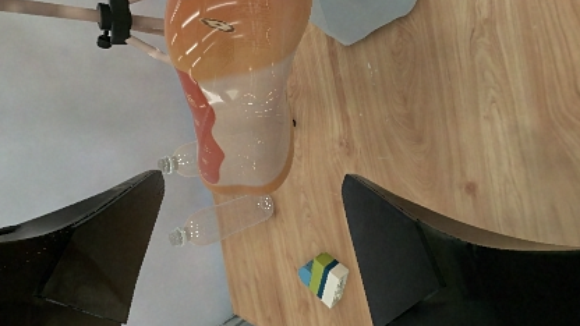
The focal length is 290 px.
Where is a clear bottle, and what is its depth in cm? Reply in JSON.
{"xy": [251, 209], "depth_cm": 55.6}
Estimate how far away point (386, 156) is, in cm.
41.1
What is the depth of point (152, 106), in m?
0.737
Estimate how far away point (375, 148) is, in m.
0.421
